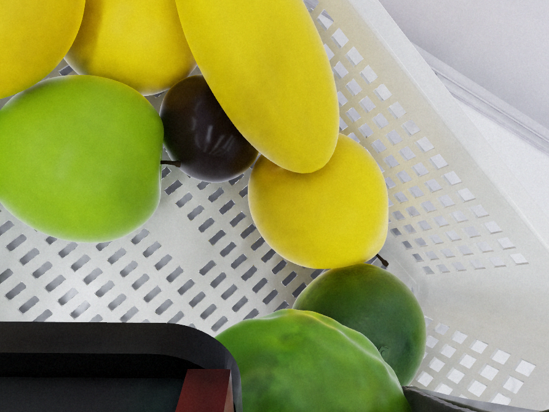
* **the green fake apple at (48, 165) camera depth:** 7 inches.
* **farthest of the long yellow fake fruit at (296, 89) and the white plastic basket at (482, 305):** The white plastic basket.
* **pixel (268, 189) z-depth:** 8 inches.
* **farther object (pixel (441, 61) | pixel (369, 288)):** Pixel (441, 61).
